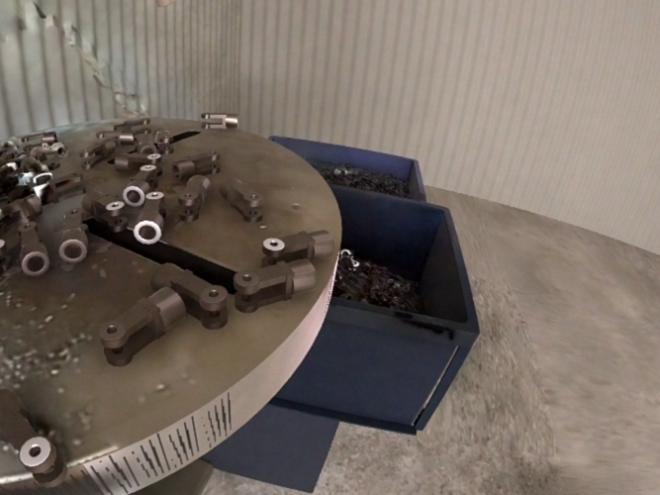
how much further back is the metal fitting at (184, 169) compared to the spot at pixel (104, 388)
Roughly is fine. 13 cm.
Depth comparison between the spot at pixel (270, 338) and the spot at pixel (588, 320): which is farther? The spot at pixel (588, 320).
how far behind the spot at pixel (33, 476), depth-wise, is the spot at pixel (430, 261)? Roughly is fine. 59 cm.
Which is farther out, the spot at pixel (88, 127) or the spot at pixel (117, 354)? The spot at pixel (88, 127).
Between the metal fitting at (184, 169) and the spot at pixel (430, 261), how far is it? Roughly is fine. 50 cm.
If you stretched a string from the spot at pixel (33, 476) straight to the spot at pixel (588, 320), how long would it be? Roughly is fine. 210 cm.
